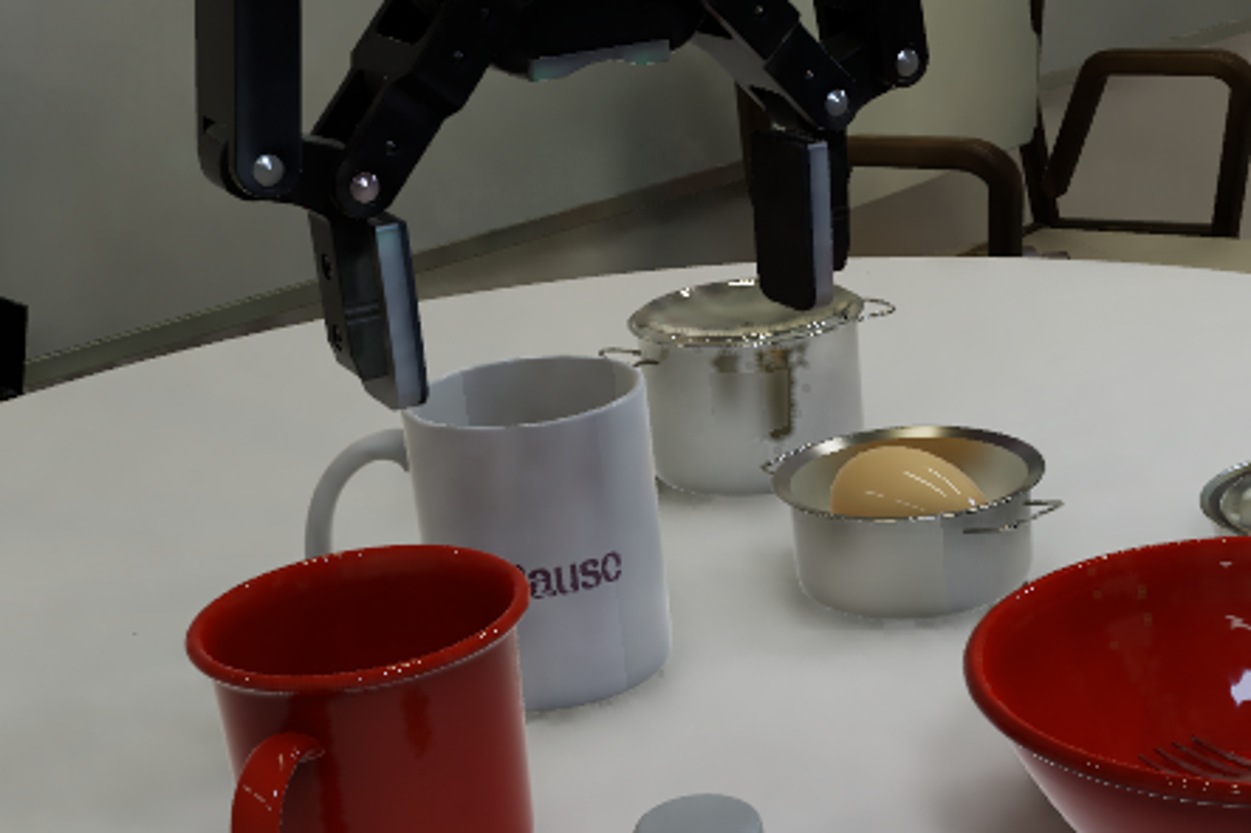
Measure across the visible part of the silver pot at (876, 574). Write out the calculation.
True size ≈ 8.6 cm
Opposite edges: (793, 551), (1030, 492)
Apparent size = sqrt((1030 - 793)^2 + (551 - 492)^2) = 244 px
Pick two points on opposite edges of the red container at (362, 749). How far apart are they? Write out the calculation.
True size ≈ 7.9 cm
Opposite edges: (226, 743), (527, 739)
Apparent size = sqrt((527 - 226)^2 + (743 - 739)^2) = 301 px
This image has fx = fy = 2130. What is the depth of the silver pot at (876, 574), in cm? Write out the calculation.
Depth = focal length * true size / apparent size = 2130 * 8.6 / 244 = 75.1 cm
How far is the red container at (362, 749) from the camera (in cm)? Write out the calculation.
Depth = focal length * true size / apparent size = 2130 * 7.9 / 301 = 55.9 cm
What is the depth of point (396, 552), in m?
0.614
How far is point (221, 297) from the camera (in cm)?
193.1
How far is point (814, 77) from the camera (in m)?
0.435
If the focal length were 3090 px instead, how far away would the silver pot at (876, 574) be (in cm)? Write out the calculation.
Depth = focal length * true size / apparent size = 3090 * 8.6 / 244 = 108.9 cm
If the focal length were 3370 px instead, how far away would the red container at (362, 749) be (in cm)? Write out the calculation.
Depth = focal length * true size / apparent size = 3370 * 7.9 / 301 = 88.4 cm
